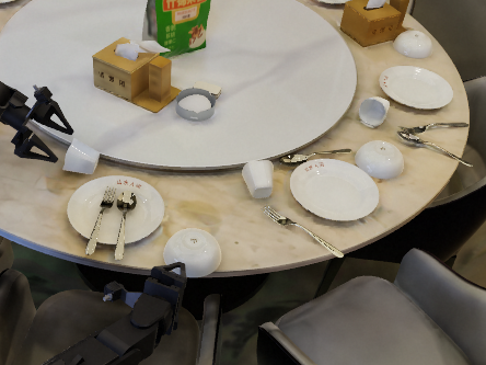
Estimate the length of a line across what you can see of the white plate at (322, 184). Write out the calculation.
Real size ≈ 20.3 cm
Edge pixels: (291, 190), (378, 190)
Apparent size = 378 − 291 = 87 px
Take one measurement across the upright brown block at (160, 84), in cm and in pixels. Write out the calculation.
Real size ≈ 11.3 cm
Edge pixels: (160, 56), (160, 102)
Apparent size = 102 − 56 = 46 px
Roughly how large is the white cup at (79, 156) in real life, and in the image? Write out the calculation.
Real size ≈ 7.1 cm
Edge pixels: (66, 153), (98, 161)
Apparent size = √((98 − 66)² + (161 − 153)²) = 33 px
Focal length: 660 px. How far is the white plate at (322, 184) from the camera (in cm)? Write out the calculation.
Distance from the camera = focal length × real size / apparent size = 660 × 20.3 / 87 = 154.0 cm
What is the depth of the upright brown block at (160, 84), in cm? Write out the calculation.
Distance from the camera = focal length × real size / apparent size = 660 × 11.3 / 46 = 162.1 cm
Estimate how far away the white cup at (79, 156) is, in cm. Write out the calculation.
Distance from the camera = focal length × real size / apparent size = 660 × 7.1 / 33 = 142.0 cm
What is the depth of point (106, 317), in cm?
160.8
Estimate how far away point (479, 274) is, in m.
2.411
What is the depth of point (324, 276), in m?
2.094
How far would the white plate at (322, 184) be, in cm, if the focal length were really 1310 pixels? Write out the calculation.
Distance from the camera = focal length × real size / apparent size = 1310 × 20.3 / 87 = 305.7 cm
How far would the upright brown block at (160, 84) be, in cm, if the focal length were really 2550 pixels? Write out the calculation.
Distance from the camera = focal length × real size / apparent size = 2550 × 11.3 / 46 = 626.4 cm
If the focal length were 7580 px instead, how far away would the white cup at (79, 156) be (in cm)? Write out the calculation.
Distance from the camera = focal length × real size / apparent size = 7580 × 7.1 / 33 = 1630.8 cm
